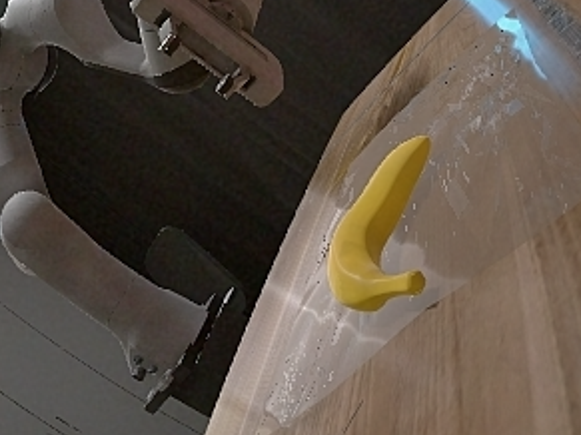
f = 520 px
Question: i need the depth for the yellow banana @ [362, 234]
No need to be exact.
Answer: 33 cm.

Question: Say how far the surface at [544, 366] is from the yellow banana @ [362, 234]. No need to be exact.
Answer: 18 cm.

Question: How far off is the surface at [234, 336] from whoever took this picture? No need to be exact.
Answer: 88 cm.

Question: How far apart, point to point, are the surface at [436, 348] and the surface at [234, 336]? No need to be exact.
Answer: 70 cm.

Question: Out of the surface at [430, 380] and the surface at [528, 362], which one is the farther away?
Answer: The surface at [430, 380].

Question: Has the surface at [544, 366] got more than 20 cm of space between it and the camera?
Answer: Nope.

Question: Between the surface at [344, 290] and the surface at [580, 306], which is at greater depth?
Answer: The surface at [344, 290].

